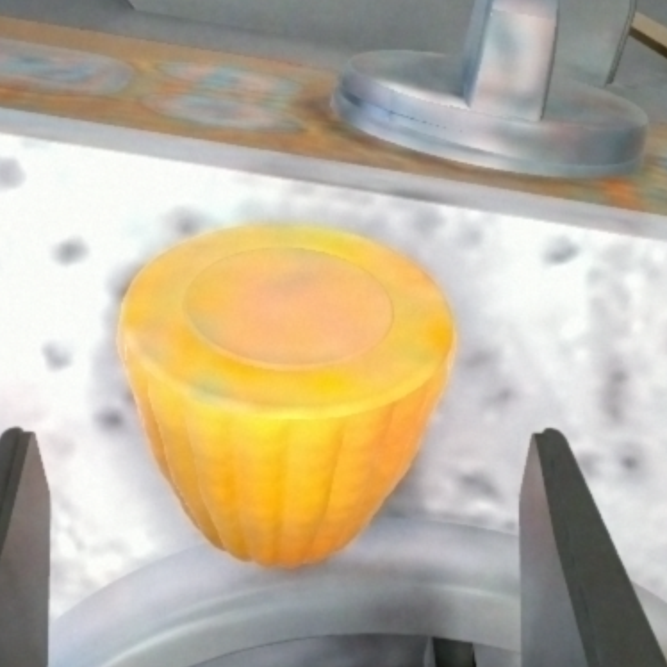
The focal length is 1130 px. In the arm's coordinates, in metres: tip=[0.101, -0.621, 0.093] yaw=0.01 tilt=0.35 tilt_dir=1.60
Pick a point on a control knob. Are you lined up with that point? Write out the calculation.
Control knob: pixel (453, 91)
Spot straight below the gripper: (291, 339)
Error right in the picture ≈ 0.025 m
Error up in the picture ≈ 0.022 m
Picture right, in the arm's axes = (cos(yaw), sin(yaw)) = (cos(0.01), sin(0.01)) = (1.000, 0.010)
Picture up, in the arm's axes = (-sin(yaw), cos(yaw)) = (-0.010, 1.000)
Move = error right * picture right + error up * picture up = 0.025 * (1.000, 0.010) + 0.022 * (-0.010, 1.000) = (0.025, 0.022) m
Target = tip + move = (0.101, -0.621) + (0.025, 0.022) = (0.126, -0.599) m
Distance to move = sqrt(0.025^2 + 0.022^2) = 0.033 m
Lined up (within 0.02 m)? 0.033 >= 0.02, so no
